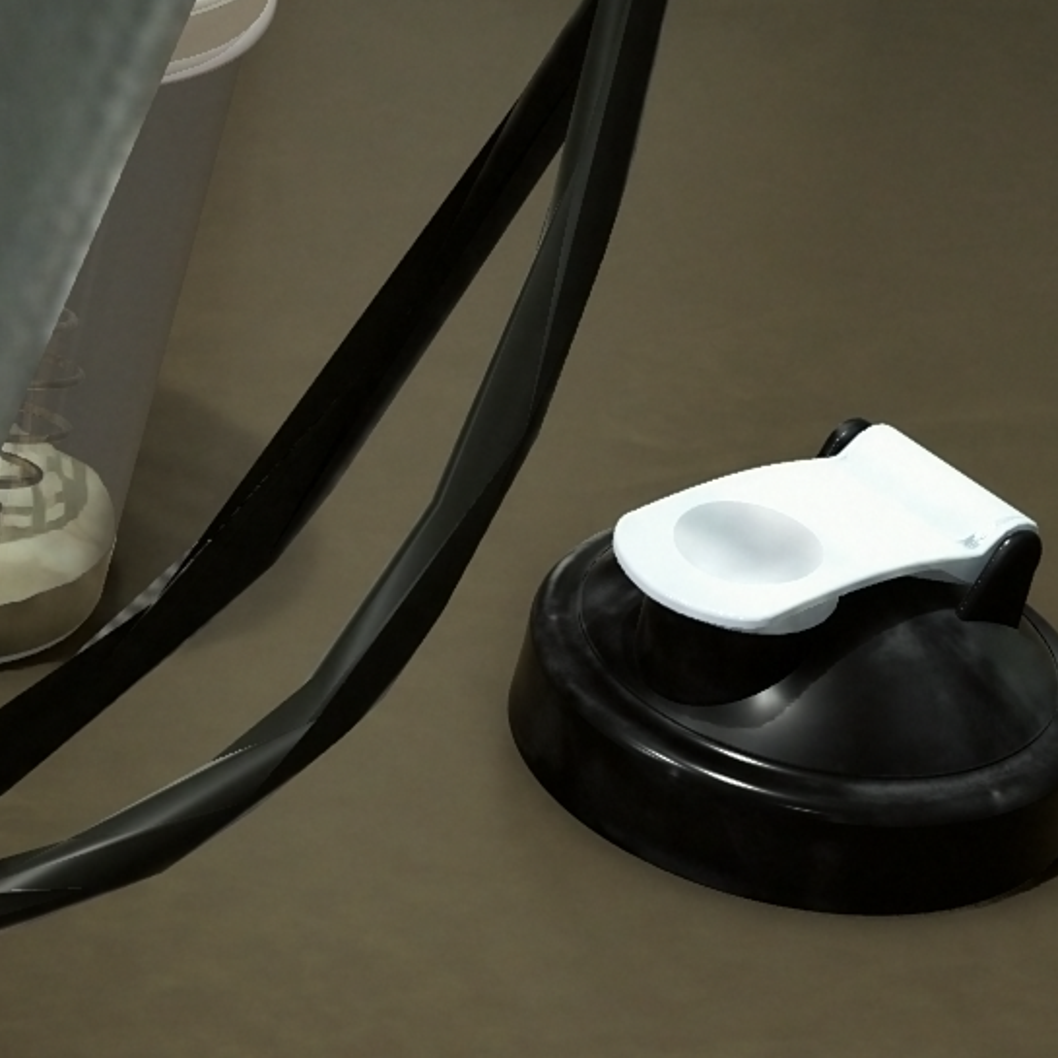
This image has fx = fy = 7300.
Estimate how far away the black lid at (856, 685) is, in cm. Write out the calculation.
Real size ≈ 8.6 cm
Edges: (566, 809), (1034, 610)
Size in the image = √((1034 - 566)² + (809 - 610)²) = 509 px
Distance = focal length × real size / size in the image = 7300 × 8.6 / 509 = 123.3 cm
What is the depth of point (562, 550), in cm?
125.3
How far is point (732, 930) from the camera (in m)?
1.162
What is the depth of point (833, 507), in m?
1.189
